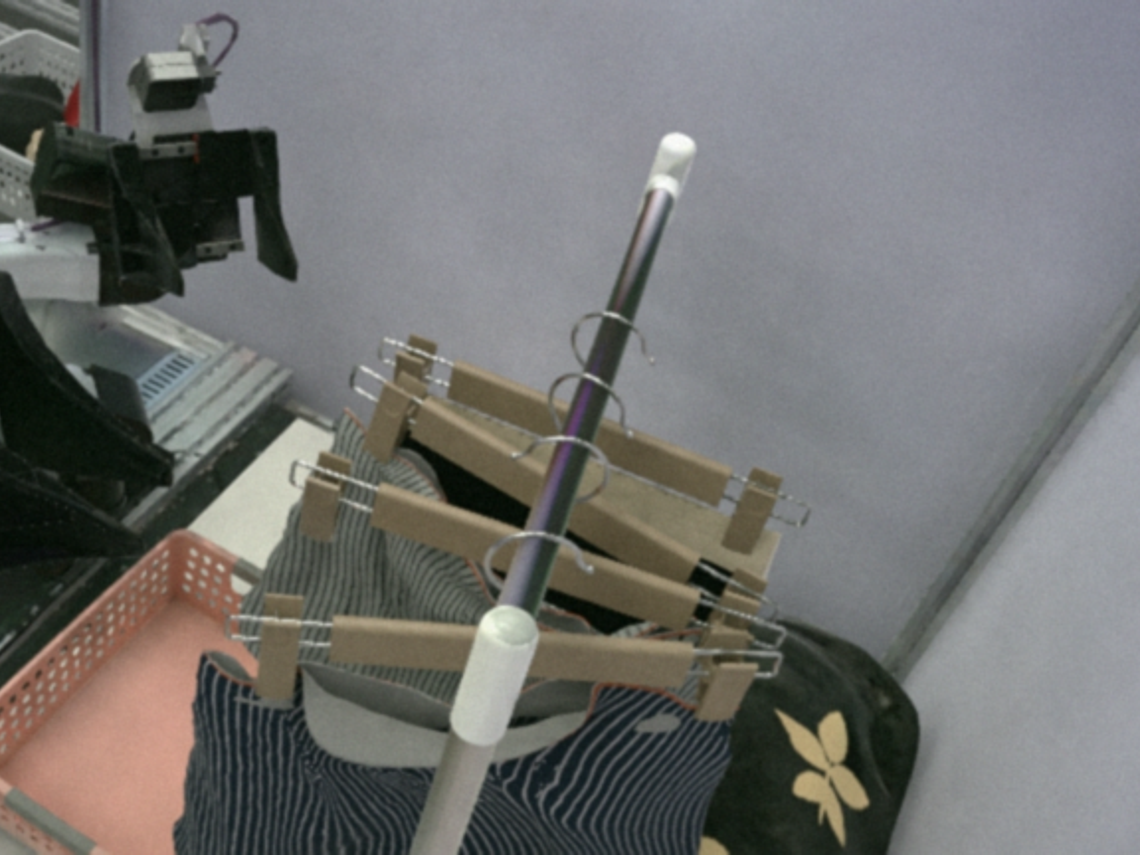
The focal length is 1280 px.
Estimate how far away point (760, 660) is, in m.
1.046
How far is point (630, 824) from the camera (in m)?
0.757
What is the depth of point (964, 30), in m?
0.958
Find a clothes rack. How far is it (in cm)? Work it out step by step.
Pixel: (475, 743)
Endpoints: (459, 690), (514, 708)
Apparent size = √((514 - 459)² + (708 - 690)²) = 58 px
Real size ≈ 2.5 cm
Depth = focal length · real size / apparent size = 1280 · 2.5 / 58 = 55.2 cm
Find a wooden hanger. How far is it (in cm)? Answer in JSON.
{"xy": [551, 654], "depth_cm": 65.3}
